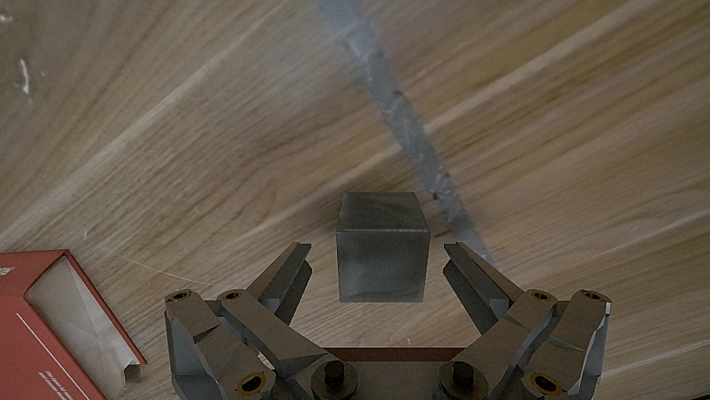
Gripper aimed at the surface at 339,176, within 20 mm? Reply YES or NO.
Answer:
NO.
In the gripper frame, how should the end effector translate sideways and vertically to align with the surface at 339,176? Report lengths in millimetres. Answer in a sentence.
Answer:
The alignment correction needed for the surface at 339,176 in the gripper's frame is 27 mm to the left and 48 mm up.
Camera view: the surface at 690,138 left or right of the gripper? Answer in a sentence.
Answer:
Relative to the end effector, the surface at 690,138 falls on the right.
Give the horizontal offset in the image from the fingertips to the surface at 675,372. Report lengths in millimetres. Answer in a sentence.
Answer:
With respect to the gripper tips, the lateral displacement of the surface at 675,372 is 329 mm to the right.
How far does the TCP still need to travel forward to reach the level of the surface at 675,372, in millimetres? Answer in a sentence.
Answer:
Moving straight along its axis, the tool tip reaches the level of the surface at 675,372 after 84 mm.
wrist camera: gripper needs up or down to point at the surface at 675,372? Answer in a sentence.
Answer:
For the fingers to point right at the surface at 675,372, the wrist-cam view says move down.
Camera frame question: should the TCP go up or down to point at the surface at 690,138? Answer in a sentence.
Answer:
From the wrist cam's viewpoint, getting the tool on the surface at 690,138 means going up.
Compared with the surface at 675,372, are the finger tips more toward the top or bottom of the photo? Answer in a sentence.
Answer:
The finger tips are nearer the top of the photo than the surface at 675,372.
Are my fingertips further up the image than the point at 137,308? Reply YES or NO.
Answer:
YES.
